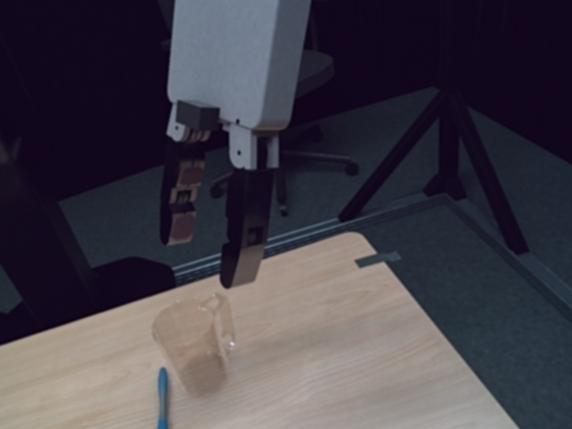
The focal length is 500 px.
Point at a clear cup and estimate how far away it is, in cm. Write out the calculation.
Position in the image: (199, 369)
Edge pixels: (186, 299), (206, 396)
Size in the image = sqrt((206 - 186)**2 + (396 - 299)**2) = 99 px
Actual size ~ 12.2 cm
Distance = focal length * actual size / size in the image = 500 * 12.2 / 99 = 61.6 cm
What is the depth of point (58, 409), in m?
0.652
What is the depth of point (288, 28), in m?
0.420
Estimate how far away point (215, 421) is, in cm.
58.7
